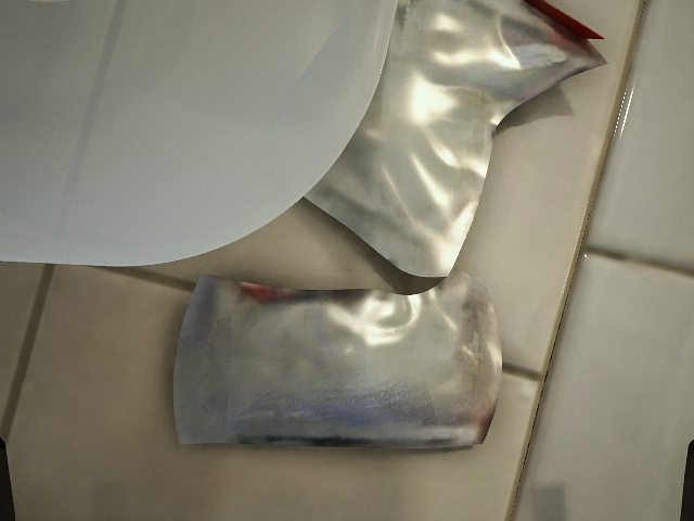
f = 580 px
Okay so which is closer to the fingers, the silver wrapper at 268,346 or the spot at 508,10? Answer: silver wrapper at 268,346
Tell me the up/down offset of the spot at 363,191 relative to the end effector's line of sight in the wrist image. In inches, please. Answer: up 1.4
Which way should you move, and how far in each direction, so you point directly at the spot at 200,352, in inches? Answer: left 1.2, up 0.1
